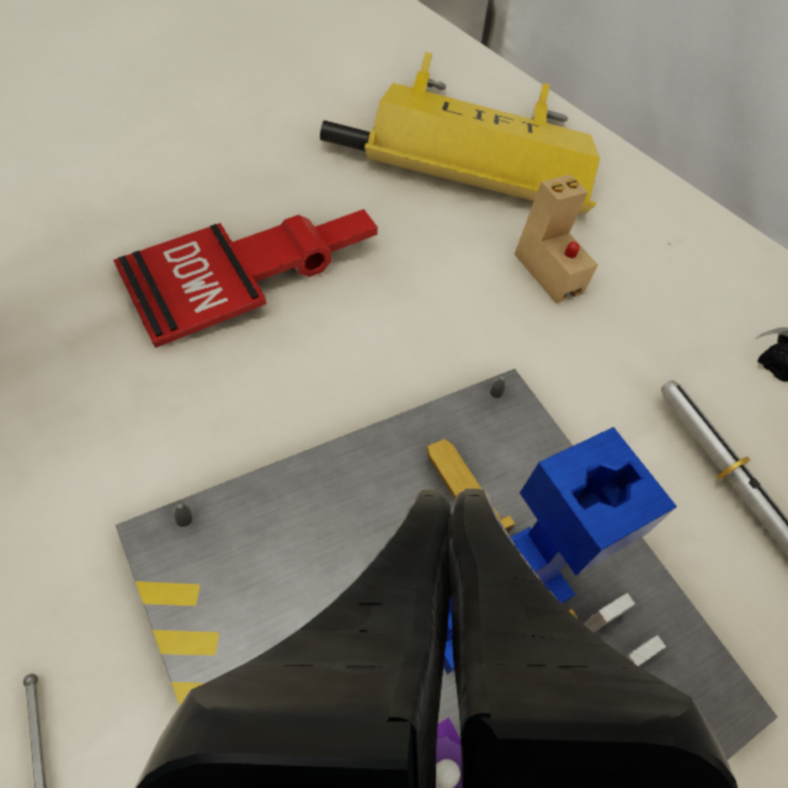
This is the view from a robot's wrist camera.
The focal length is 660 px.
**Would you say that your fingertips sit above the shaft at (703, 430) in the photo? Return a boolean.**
False.

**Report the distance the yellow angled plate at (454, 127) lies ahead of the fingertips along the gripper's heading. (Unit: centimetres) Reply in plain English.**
41.0 cm along the approach axis.

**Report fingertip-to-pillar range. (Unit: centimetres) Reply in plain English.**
I estimate 10.7 cm.

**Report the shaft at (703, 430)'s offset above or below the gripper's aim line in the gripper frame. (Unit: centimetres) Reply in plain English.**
You'd move 8.5 cm down.

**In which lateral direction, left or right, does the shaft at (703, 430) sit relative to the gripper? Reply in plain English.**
Easy: right.

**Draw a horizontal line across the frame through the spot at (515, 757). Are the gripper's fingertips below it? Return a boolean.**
False.

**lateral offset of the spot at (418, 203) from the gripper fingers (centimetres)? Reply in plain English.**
Should be 2.7 cm left.

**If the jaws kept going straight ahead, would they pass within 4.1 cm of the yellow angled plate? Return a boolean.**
False

